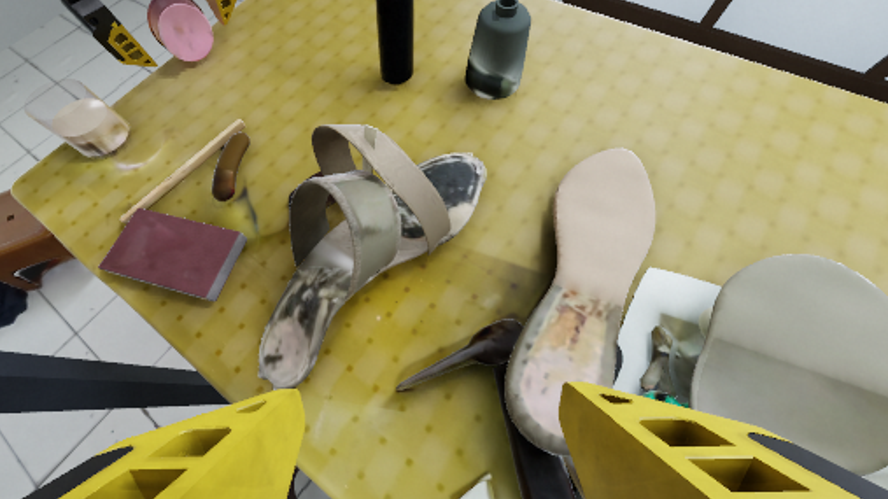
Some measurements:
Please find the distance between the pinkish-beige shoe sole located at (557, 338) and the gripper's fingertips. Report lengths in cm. About 12.2 centimeters from the pinkish-beige shoe sole located at (557, 338).
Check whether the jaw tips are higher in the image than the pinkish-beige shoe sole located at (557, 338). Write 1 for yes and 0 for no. 0.
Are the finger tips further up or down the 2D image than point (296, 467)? The finger tips are further up in the 2D image.
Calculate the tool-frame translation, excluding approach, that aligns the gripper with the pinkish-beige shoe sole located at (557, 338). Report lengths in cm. The in-plane displacement from the gripper axis to the pinkish-beige shoe sole located at (557, 338) amounts to 7.6 centimeters right and 4.1 centimeters down.
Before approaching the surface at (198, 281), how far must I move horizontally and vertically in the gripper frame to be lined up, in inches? To center the surface at (198, 281) on the tool axis, the gripper moves 6.7 inches left and 1.5 inches down.
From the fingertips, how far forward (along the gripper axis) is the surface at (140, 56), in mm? Still 305 millimeters.
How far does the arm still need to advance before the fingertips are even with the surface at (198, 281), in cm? Close to 15.1 centimeters.
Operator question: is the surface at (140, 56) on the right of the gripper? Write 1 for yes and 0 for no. 0
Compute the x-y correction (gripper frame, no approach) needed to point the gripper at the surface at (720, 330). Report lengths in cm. To center the surface at (720, 330) on the tool axis, the gripper moves 16.7 centimeters right and 3.5 centimeters down.
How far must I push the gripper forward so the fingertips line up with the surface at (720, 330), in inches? That'd be 3.4 inches.
